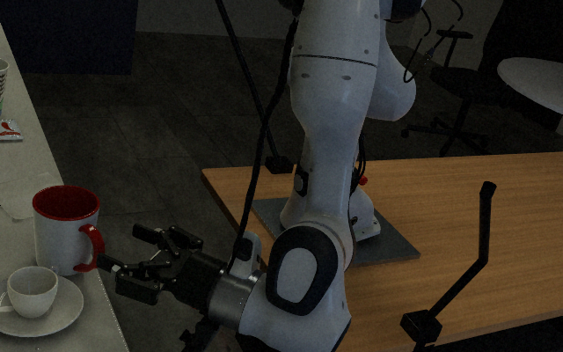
Judging from the image, how far is the small white espresso cup seen at (x=29, y=291) from the white red mug seen at (x=72, y=244) (millimeters)?
=> 86 mm.
Work out how far the white packet seen at (x=11, y=133) is from the camera's viewpoint. I need it in millimeters.
=> 1252 mm.
Where along the depth axis is point (x=309, y=187), counting from the camera (millimeters)?
=> 904 mm.
Check: the small white espresso cup seen at (x=29, y=291) nearer than 400 mm to camera? Return a boolean.
=> False
Depth to the white red mug seen at (x=72, y=244), please. I need it in millimeters.
=> 900 mm.
For point (x=535, y=199) and point (x=12, y=286), which is farther from the camera?
=> Point (x=535, y=199).
